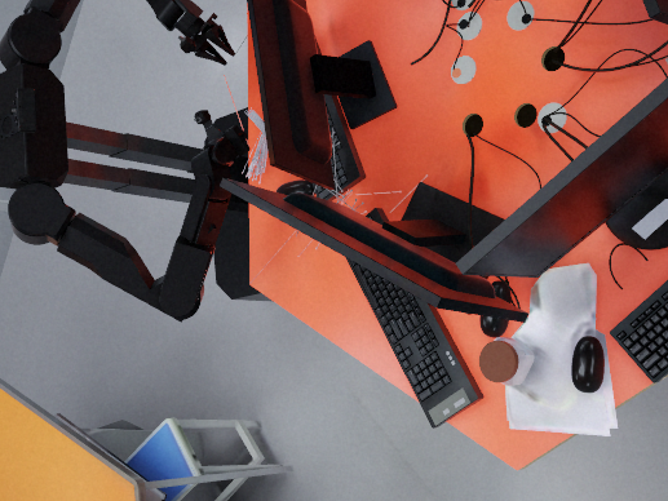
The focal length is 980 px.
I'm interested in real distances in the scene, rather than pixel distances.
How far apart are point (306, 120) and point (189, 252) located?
0.39m

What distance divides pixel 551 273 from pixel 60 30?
1.22 meters

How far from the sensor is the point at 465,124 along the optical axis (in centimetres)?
207.7

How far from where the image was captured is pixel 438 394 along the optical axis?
6.677 feet

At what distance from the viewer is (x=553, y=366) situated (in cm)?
190.3

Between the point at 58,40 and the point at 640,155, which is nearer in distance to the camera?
the point at 640,155

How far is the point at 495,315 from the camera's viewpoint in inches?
68.99

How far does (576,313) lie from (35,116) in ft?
3.88

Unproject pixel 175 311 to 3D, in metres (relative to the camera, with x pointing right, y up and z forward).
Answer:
(-0.352, -0.136, 2.153)

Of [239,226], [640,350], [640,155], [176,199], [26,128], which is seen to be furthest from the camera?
[239,226]

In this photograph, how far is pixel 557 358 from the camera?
189.9cm

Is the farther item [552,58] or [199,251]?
[199,251]

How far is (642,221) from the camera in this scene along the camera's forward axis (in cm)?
180.0

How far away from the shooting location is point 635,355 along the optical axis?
1.79 metres

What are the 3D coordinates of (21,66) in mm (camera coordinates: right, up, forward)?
(-693, 408, 2135)

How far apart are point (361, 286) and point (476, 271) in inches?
21.88

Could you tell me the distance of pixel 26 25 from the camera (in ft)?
7.12
